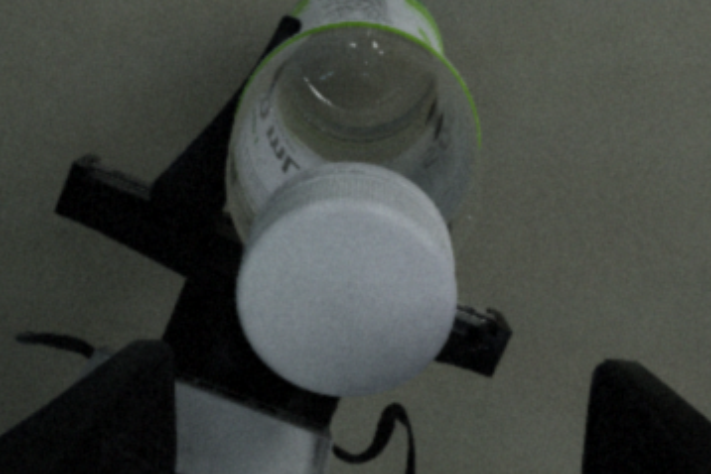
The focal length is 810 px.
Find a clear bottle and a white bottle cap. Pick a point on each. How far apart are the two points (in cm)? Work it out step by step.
Clear bottle: pixel (350, 44), depth ≈ 19.8 cm
White bottle cap: pixel (388, 286), depth ≈ 14.1 cm
Difference in the image plane ≈ 4.8 cm
Depth difference = 19.8 - 14.1 = 5.7 cm
Distance = √(difference in the image plane² + depth difference²) = √(4.8² + 5.7²) = 7.5 cm
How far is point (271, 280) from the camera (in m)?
0.14
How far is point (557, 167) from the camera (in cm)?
36.1
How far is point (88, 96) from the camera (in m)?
0.56
